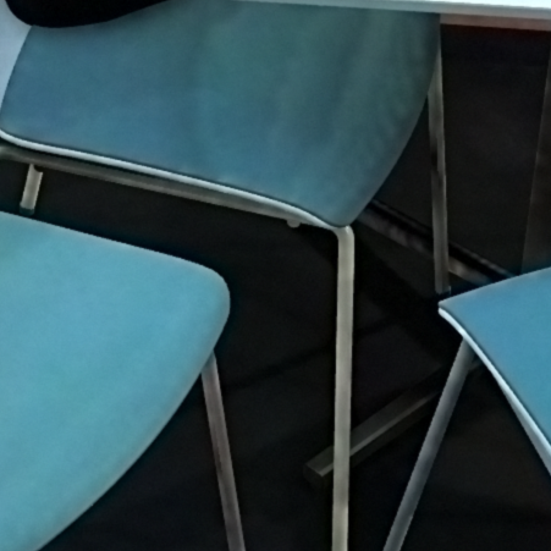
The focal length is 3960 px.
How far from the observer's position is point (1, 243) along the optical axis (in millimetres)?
3824

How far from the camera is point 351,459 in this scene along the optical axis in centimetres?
427.5

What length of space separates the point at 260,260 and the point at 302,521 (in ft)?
1.43

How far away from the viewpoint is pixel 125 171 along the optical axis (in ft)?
13.03

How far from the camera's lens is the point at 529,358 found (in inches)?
146.86

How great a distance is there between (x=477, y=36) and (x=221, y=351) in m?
0.70

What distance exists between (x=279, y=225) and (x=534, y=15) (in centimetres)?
94.4

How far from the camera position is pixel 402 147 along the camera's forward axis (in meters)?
4.01

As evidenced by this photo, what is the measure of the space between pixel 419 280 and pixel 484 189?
19.2cm

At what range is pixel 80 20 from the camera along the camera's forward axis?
13.544 ft

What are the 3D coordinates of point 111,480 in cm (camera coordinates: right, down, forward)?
(-14.9, 18.7, 360.5)

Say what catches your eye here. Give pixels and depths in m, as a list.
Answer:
- chair (29, 405): 3.646 m

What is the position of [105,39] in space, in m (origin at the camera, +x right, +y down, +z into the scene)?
(-0.177, -0.245, 4.119)

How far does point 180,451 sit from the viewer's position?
4324mm

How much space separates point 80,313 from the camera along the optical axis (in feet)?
12.30
